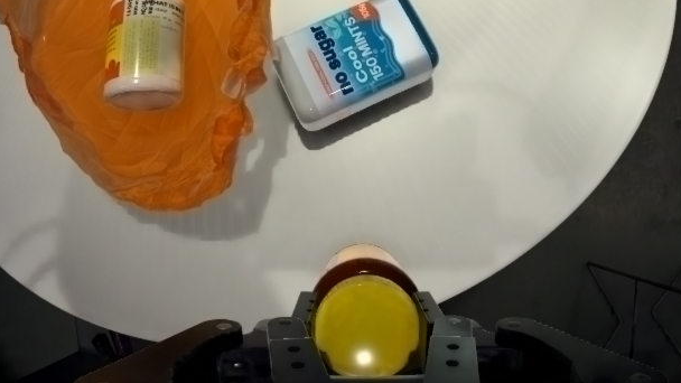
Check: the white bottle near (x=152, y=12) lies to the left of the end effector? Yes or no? Yes.
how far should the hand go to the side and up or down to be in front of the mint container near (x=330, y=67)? Left 2 centimeters / up 12 centimeters.
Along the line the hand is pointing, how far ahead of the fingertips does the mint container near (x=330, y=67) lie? About 7 centimeters.
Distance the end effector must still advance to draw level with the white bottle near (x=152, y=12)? About 7 centimeters.
